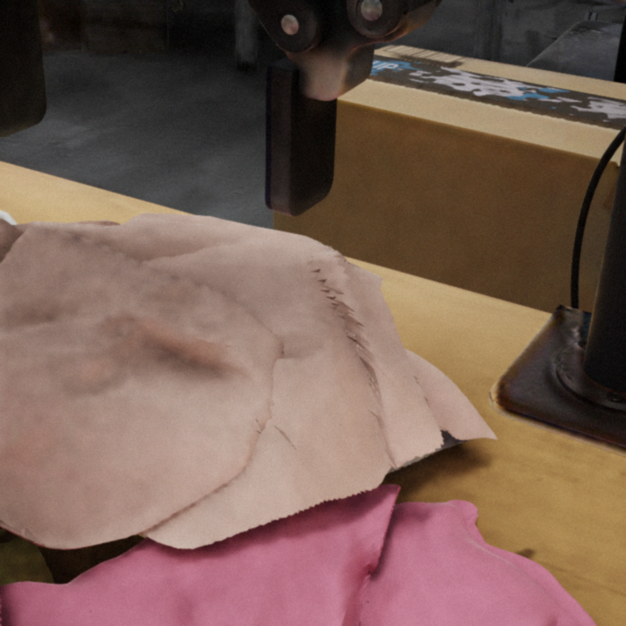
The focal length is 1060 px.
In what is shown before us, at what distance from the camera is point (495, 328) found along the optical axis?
0.439m

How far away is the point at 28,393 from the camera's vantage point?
0.248 metres

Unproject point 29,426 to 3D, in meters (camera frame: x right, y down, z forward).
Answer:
(-0.066, 0.026, 0.246)

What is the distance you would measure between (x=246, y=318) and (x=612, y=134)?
0.647m

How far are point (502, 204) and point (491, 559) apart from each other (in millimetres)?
605

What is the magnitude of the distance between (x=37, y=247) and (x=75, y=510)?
7.5 centimetres

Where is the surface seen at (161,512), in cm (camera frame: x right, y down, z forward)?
(-3.5, 4.7, 24.7)

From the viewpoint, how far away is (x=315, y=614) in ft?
0.808

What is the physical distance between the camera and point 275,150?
24.0 centimetres

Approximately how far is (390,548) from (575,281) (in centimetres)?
19.3

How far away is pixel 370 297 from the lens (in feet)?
1.030

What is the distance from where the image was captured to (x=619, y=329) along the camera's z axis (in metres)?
0.375

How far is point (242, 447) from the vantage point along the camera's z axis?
0.254m

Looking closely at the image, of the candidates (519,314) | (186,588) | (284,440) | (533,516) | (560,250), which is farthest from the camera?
(560,250)

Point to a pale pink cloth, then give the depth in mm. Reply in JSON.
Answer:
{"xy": [117, 355], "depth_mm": 261}

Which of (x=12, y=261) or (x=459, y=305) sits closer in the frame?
(x=12, y=261)

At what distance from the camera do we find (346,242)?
3.194 ft

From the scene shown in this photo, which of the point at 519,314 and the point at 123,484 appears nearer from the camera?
the point at 123,484
